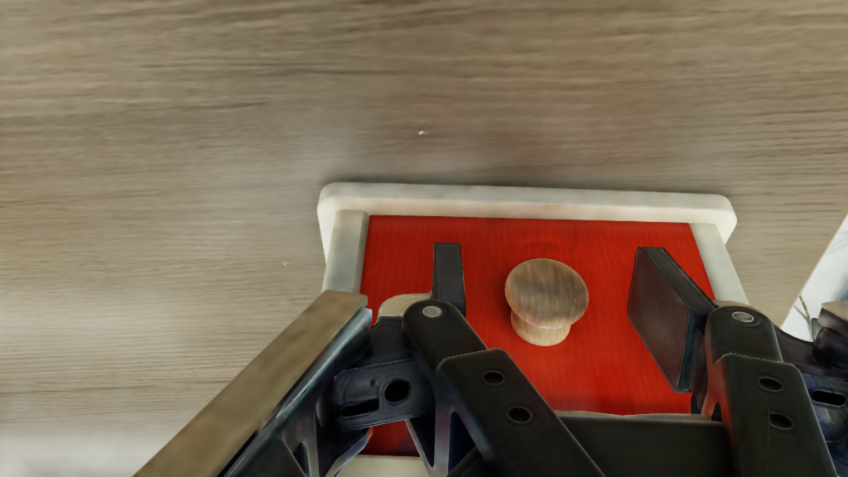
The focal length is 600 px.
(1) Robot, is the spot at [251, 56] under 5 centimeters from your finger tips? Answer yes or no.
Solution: No
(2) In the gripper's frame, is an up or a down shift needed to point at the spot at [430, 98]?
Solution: Up
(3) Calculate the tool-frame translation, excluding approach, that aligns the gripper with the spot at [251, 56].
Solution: Left by 8.6 centimeters, up by 5.4 centimeters
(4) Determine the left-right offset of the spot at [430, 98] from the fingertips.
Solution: Left by 3.3 centimeters
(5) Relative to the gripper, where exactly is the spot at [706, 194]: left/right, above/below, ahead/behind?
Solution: Right by 6.5 centimeters, up by 0.6 centimeters, forward by 5.1 centimeters
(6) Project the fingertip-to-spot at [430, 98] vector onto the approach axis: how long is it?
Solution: 3.8 centimeters
